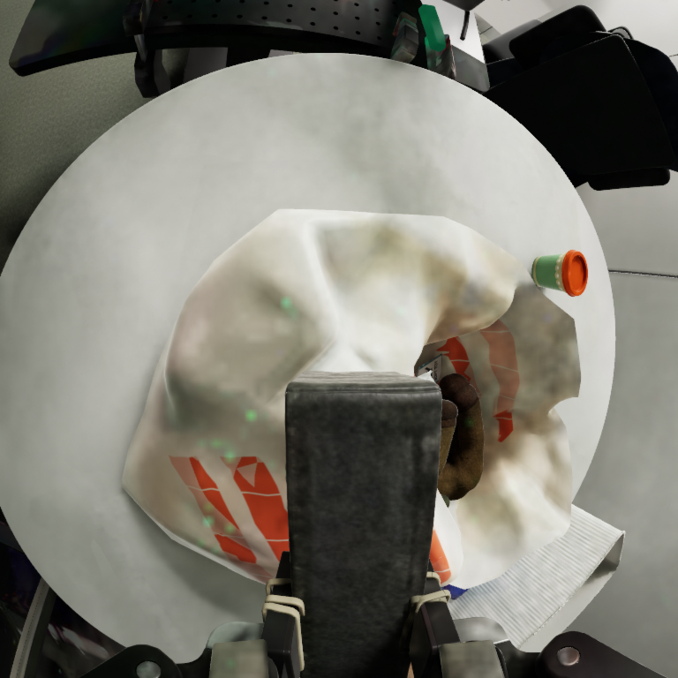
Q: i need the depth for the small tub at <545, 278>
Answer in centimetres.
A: Roughly 32 centimetres.
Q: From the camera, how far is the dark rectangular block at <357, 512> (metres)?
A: Roughly 0.06 metres.
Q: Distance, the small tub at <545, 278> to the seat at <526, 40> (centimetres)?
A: Roughly 53 centimetres.
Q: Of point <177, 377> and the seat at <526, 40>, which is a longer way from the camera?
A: The seat at <526, 40>.
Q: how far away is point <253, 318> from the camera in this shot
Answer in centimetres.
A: Roughly 16 centimetres.
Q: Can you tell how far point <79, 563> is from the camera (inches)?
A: Roughly 8 inches.
